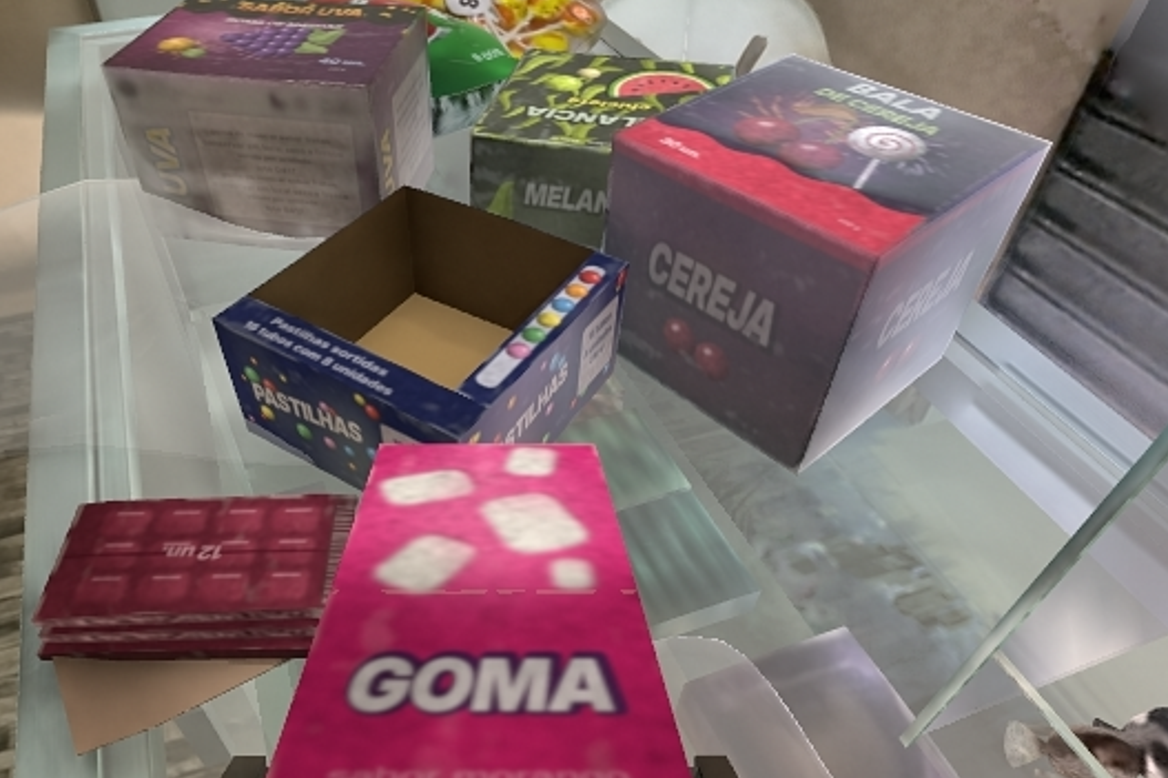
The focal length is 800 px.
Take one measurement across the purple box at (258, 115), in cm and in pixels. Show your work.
True span ≈ 17.0 cm
Edges: (113, 105), (432, 127)
Span in pixels = √((432 - 113)² + (127 - 105)²) = 320 px
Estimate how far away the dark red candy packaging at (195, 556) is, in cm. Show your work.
True span ≈ 5.8 cm
Edges: (195, 499), (195, 659)
Span in pixels = 659 - 499 = 160 px
Distance from the camera = focal length · true span / span in pixels = 800 · 5.8 / 160 = 29.0 cm
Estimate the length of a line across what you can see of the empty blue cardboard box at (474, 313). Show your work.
True span ≈ 16.5 cm
Edges: (230, 377), (626, 275)
Span in pixels = √((626 - 230)² + (377 - 275)²) = 409 px
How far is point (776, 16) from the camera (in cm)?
164.8
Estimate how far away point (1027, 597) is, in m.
0.192
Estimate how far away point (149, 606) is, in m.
0.259
